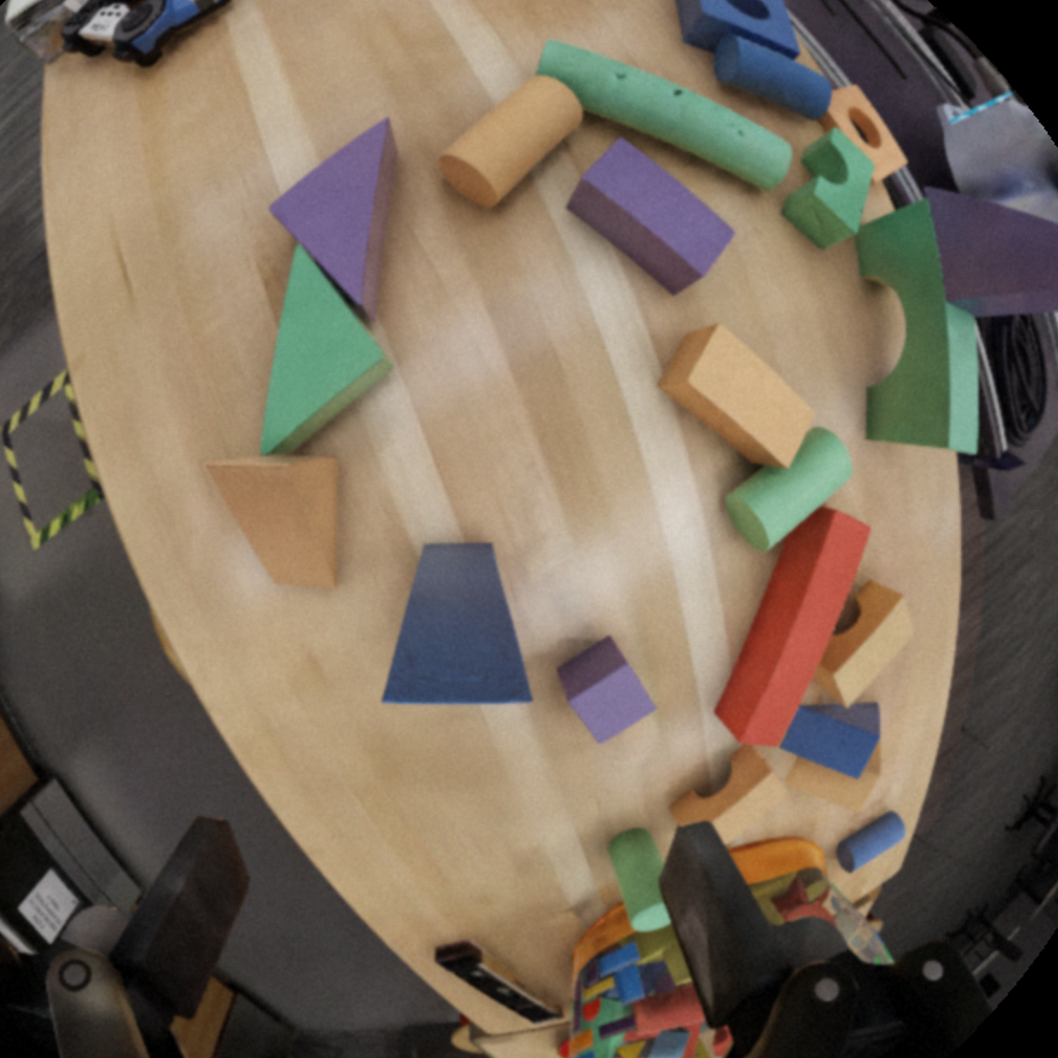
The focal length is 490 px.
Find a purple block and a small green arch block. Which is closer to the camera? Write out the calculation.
Purple block: pixel (612, 681), depth ≈ 23.5 cm
Small green arch block: pixel (844, 187), depth ≈ 17.4 cm
Compare the depths: 17.4 < 23.5
Closer to the camera: small green arch block
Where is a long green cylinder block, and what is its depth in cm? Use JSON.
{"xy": [702, 137], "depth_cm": 18.1}
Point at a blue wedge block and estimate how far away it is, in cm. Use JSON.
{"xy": [820, 725], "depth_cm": 27.1}
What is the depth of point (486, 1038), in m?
0.410
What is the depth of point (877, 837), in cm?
30.0
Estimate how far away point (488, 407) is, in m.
0.242
